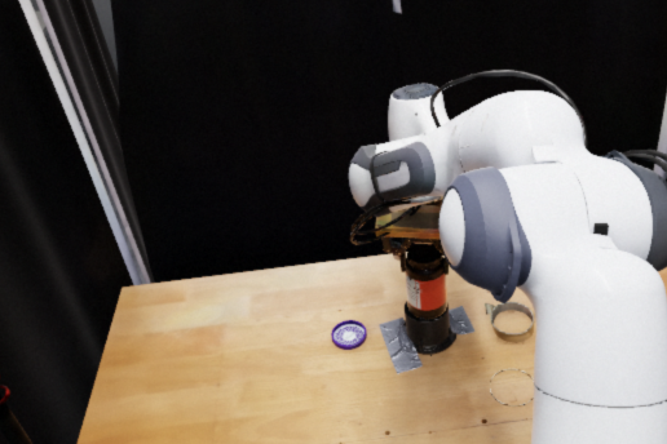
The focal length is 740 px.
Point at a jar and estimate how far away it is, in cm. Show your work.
Position in the image: (420, 260)
Edge pixels: (405, 282), (447, 279)
Span in the image = √((447 - 405)² + (282 - 279)²) = 42 px
Physical span ≈ 7.1 cm
Distance from the camera = focal length · physical span / span in the image = 740 · 7.1 / 42 = 125.1 cm
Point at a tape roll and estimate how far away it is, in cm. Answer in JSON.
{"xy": [525, 334], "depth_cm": 133.3}
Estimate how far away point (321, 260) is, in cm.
189.5
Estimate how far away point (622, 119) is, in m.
1.702
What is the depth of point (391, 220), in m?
1.114
